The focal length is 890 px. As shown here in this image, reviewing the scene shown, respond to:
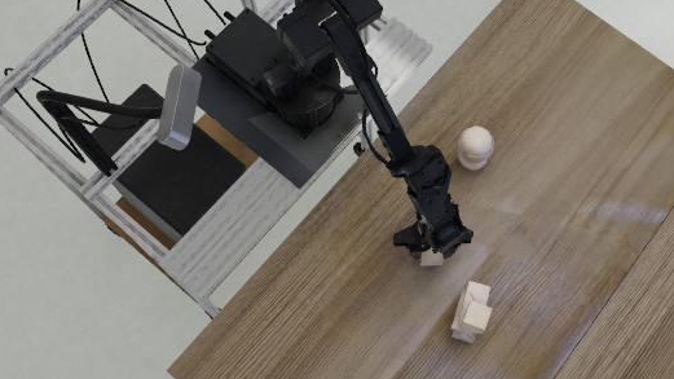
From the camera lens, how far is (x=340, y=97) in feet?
4.244

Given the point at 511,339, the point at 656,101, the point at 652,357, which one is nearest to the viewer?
the point at 652,357

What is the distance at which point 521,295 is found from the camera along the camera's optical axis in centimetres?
120.2

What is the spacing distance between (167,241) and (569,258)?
35.43 inches

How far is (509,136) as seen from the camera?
4.186 ft

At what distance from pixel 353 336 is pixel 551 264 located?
0.288m

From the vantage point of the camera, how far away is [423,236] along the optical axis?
42.06 inches

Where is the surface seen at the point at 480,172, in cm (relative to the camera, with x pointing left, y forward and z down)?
(-20.5, 126.1, -2.4)

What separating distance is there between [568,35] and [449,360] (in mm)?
521

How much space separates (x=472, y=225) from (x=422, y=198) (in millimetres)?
253

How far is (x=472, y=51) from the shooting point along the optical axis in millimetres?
1322

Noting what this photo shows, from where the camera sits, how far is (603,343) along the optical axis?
1.044 metres

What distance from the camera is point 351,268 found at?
1227mm

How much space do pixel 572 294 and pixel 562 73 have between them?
33.4 centimetres

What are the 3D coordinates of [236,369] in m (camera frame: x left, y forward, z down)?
(0.131, 1.193, 0.236)

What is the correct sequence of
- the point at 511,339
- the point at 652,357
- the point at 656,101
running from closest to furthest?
the point at 652,357 < the point at 511,339 < the point at 656,101

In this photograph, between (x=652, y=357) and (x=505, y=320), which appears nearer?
(x=652, y=357)

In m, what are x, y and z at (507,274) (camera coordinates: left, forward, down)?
(-0.234, 1.212, 0.117)

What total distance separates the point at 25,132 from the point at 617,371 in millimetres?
898

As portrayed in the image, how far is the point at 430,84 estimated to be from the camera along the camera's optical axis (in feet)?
4.292

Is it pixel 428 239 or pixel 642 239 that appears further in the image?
pixel 642 239

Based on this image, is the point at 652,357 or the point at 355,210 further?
the point at 355,210

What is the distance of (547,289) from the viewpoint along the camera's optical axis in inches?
47.36
